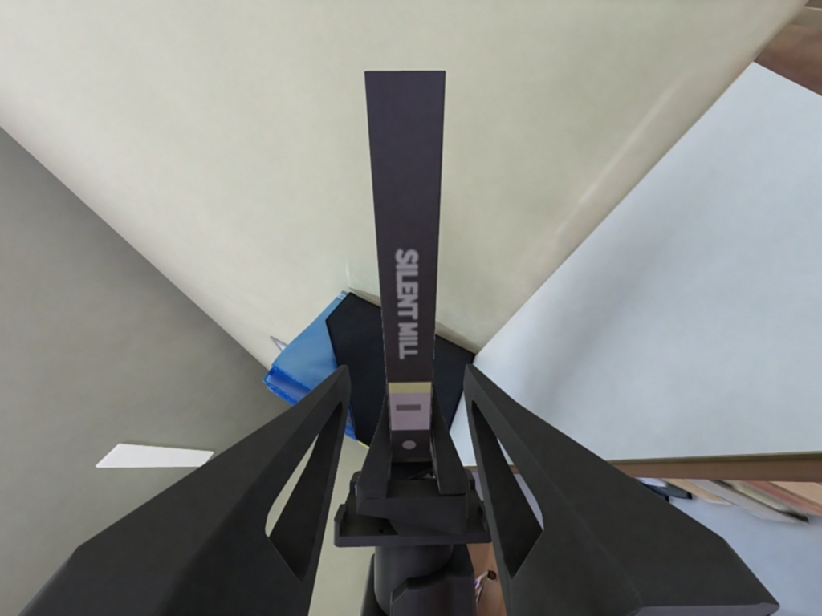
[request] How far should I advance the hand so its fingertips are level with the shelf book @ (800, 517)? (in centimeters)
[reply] 1.9cm.
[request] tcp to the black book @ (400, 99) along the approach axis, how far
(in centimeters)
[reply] 2.6cm.
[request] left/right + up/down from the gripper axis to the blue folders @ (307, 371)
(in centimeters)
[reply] Left: 19.1cm / down: 24.8cm.
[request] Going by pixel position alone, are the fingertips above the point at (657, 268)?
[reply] Nope.
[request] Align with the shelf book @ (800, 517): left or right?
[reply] Right.
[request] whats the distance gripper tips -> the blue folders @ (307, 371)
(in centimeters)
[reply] 40.7cm.
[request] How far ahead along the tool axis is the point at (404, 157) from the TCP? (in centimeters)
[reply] 2.6cm.
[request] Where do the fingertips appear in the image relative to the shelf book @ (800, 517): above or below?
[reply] Above.
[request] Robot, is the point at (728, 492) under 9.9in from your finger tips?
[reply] Nope.
